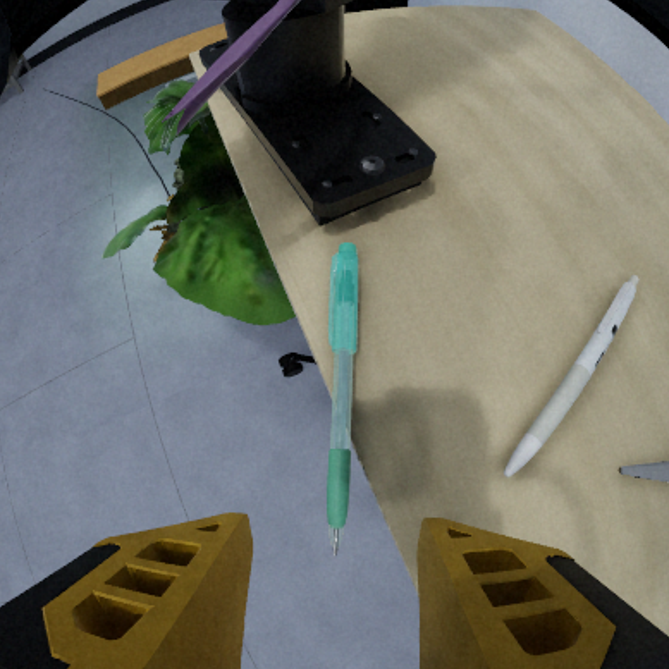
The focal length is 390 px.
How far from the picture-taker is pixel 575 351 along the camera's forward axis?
0.549ft

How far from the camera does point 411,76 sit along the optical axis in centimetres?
24.2

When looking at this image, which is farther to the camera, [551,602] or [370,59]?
[370,59]

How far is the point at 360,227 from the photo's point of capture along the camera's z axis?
19.2 cm

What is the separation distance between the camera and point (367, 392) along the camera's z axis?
6.42 inches

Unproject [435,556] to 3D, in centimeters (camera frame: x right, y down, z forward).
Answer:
(2.1, 4.5, 6.8)

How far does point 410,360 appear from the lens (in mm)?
168

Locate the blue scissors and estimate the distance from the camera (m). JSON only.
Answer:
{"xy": [650, 472], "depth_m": 0.140}

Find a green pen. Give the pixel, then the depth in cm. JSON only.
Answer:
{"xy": [344, 288], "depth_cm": 16.8}

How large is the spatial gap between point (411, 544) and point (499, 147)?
0.23 meters

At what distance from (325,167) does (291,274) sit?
0.05 meters

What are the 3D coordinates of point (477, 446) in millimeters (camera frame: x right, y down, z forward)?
(62, 47, 154)

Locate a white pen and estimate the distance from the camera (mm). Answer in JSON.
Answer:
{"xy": [549, 415], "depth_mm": 147}

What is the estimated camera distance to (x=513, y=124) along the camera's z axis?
0.735 feet

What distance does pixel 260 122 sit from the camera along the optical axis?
188 millimetres

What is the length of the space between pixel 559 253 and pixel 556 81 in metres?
0.20

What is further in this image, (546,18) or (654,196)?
(546,18)

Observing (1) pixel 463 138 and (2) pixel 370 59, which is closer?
(1) pixel 463 138

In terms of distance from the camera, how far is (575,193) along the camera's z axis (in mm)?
203

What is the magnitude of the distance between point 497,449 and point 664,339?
0.13 m
